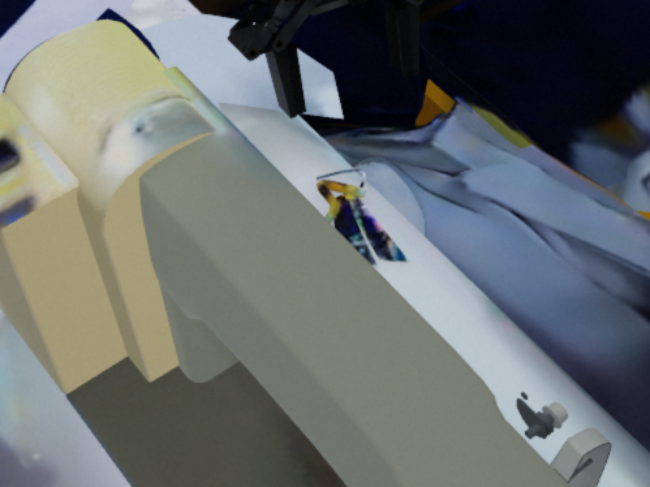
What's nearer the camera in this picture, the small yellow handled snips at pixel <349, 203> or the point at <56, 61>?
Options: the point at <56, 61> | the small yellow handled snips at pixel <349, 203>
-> the point at <56, 61>
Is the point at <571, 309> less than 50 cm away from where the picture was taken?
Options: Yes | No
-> No
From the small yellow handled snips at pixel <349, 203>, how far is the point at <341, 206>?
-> 0.8 cm
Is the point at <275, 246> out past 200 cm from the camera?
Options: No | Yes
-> No
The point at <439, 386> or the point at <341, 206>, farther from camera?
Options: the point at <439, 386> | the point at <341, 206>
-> the point at <341, 206>
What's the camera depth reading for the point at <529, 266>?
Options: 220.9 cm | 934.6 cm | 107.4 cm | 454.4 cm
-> 107.4 cm
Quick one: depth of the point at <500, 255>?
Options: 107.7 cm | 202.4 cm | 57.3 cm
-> 107.7 cm
